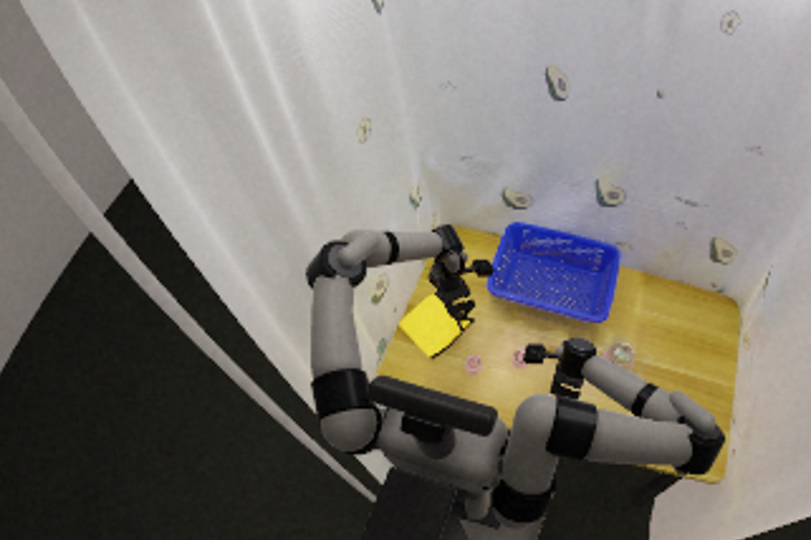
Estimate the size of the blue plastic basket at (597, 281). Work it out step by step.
True size ≈ 34.3 cm
Edge pixels: (495, 257), (616, 287)
Size in the image = √((616 - 495)² + (287 - 257)²) = 125 px
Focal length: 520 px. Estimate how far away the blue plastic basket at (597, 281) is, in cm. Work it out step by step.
Depth = focal length × true size / size in the image = 520 × 34.3 / 125 = 142.7 cm
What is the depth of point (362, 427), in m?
0.717
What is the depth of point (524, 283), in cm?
147.8
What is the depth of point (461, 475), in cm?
76.1
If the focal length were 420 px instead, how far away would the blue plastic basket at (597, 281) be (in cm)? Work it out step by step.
Depth = focal length × true size / size in the image = 420 × 34.3 / 125 = 115.2 cm
